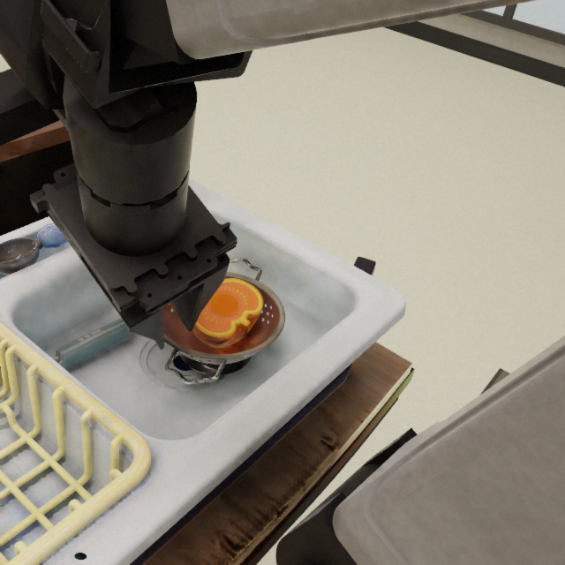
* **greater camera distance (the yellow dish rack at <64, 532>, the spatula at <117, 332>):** the spatula
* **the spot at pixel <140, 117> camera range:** 26.8 cm
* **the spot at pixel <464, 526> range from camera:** 21.0 cm
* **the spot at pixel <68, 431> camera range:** 38.4 cm
